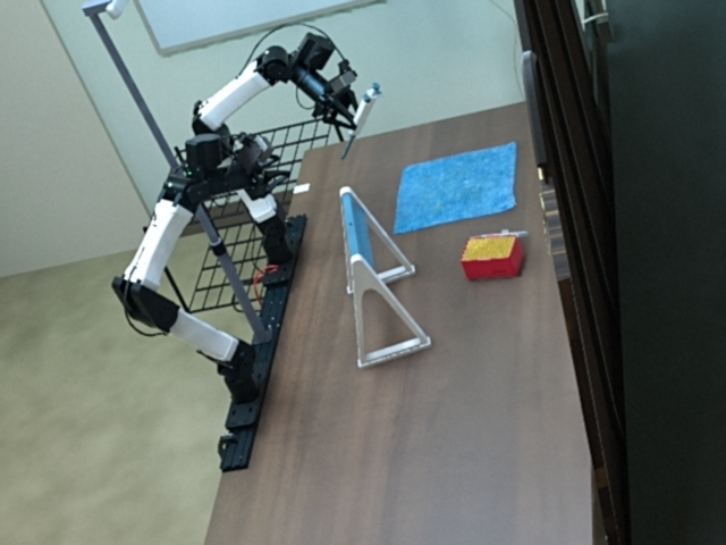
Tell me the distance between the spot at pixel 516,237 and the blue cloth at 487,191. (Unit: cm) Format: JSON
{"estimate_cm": 32}
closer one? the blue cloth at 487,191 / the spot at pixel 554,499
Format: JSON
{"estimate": "spot at pixel 554,499"}
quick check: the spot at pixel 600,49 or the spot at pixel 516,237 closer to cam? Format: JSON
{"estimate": "spot at pixel 516,237"}
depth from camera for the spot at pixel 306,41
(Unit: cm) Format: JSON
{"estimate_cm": 318}
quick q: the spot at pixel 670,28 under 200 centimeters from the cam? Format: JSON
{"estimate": false}
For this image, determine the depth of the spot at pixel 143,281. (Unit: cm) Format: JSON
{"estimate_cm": 284}
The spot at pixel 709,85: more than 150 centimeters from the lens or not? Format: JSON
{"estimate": true}
